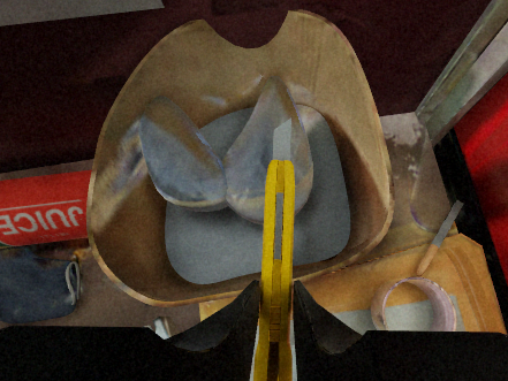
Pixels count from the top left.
The silver file, left or right of the fingertips, and how much in cm? No need to be exact.

right: 22

Would the gripper have to move left or right to meet the tape roll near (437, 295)?

right

Would a 40 centimeters advance of the TCP along its approach vector fall short of the silver file?

No

Distance the end effector must still advance to come level with the tape roll in cm? No need to be exact. Digits only.

11

